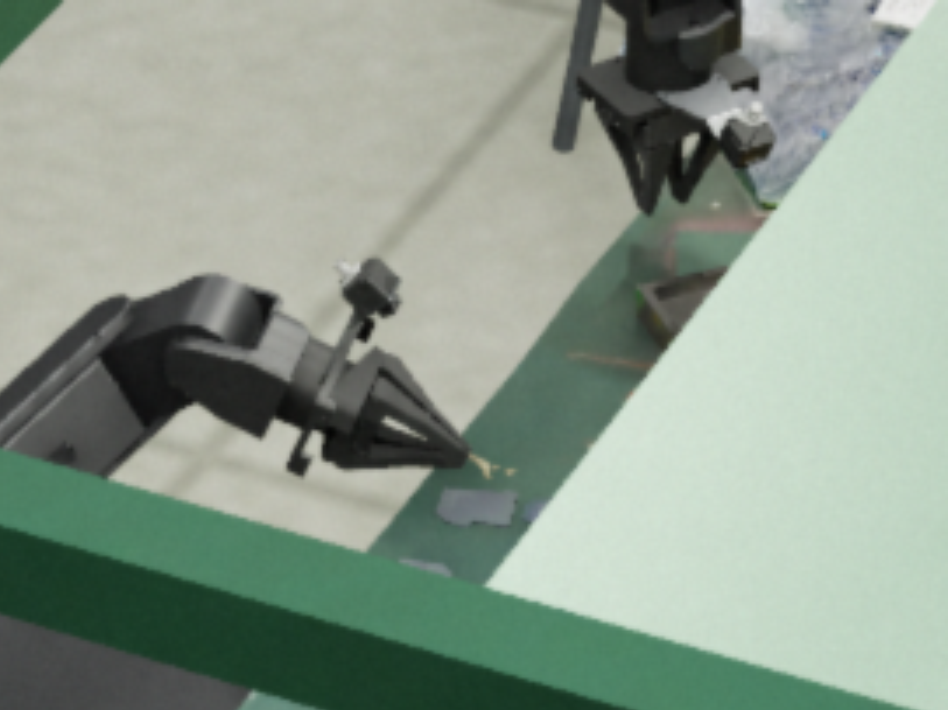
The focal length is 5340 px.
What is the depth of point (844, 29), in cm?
366.6
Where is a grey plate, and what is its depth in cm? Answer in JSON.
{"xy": [491, 512], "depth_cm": 337.4}
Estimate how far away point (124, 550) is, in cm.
184.7
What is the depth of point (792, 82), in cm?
366.1
